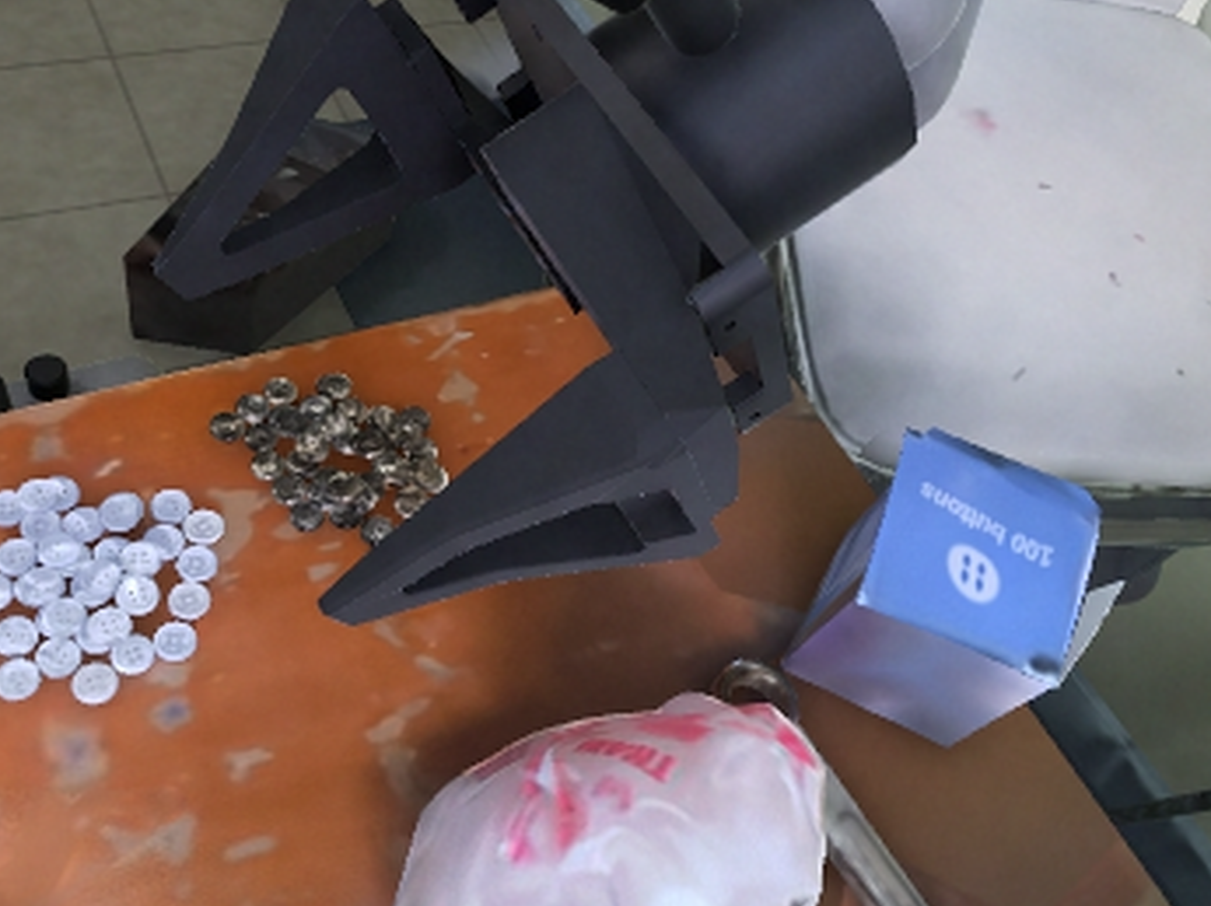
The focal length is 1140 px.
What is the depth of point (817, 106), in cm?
20.8
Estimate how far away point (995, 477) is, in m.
0.397
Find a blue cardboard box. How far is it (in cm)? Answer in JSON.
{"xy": [953, 564], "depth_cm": 38.2}
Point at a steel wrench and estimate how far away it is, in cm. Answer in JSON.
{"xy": [876, 862], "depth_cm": 39.1}
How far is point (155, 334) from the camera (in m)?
1.417
